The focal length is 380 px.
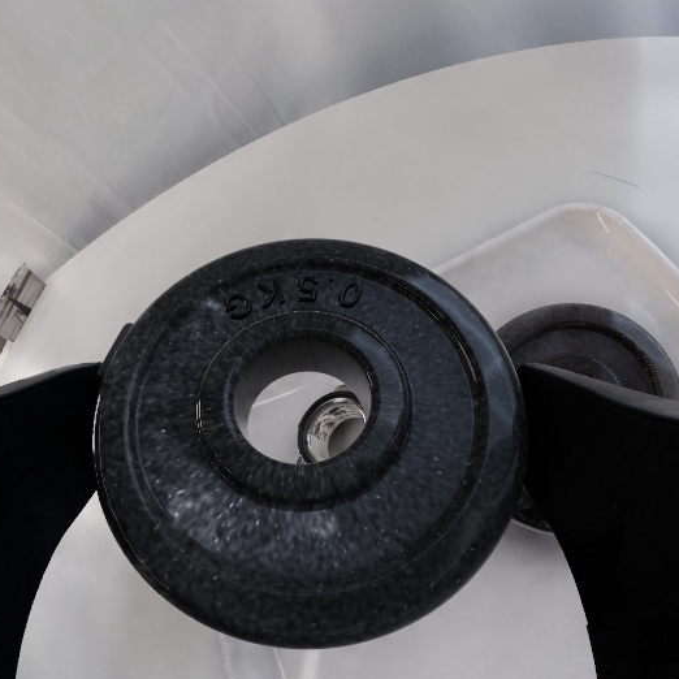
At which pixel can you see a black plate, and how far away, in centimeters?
(449, 432), 6.9 centimeters

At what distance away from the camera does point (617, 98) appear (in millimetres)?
211

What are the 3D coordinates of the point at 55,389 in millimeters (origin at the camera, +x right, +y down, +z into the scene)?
(-55, 9, 59)

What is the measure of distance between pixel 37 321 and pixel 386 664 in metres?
0.88

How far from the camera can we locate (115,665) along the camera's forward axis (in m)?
0.16

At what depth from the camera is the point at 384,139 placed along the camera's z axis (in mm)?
314

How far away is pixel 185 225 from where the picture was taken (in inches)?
16.75

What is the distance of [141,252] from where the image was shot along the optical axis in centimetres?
46.1

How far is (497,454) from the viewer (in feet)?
0.21

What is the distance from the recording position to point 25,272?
2.398ft

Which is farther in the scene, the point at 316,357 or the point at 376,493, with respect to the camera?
the point at 316,357

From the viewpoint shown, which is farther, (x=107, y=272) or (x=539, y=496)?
(x=107, y=272)

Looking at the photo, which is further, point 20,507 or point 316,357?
point 316,357

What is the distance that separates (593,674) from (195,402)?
0.481 ft

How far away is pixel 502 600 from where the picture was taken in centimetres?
10.7

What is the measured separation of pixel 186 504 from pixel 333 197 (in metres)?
0.28

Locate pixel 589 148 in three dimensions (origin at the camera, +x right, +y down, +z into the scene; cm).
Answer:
(16.9, -13.0, 19.9)
